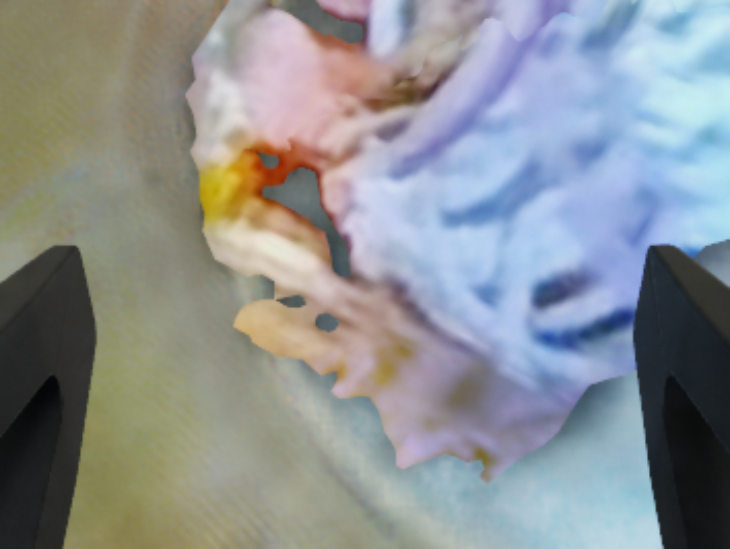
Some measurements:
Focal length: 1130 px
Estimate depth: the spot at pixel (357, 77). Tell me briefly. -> 26.1cm or so.
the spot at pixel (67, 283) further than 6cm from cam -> Yes.
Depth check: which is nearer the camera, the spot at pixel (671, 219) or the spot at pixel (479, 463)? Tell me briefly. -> That's the spot at pixel (671, 219).
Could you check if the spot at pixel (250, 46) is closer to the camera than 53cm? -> Yes.
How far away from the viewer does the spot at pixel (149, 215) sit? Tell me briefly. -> Close to 27.4cm.
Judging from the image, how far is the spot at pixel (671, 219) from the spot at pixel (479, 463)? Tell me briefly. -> ~7.7cm
